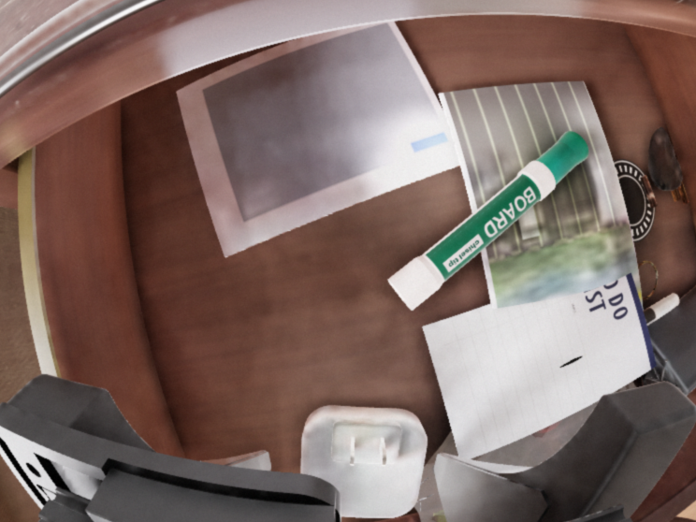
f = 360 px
### Judging from the image, how far is the green white marker at 532,190 from the white charger at 357,437? Report lengths in inches. Digits only.
5.4

### From where this photo was taken, how far away is the green white marker at 532,190? Report lengths in inches. Digits only.
5.8

### Compute the depth of the white charger at 357,437 in camera coordinates. Report lengths in inches. Digits only.
5.7

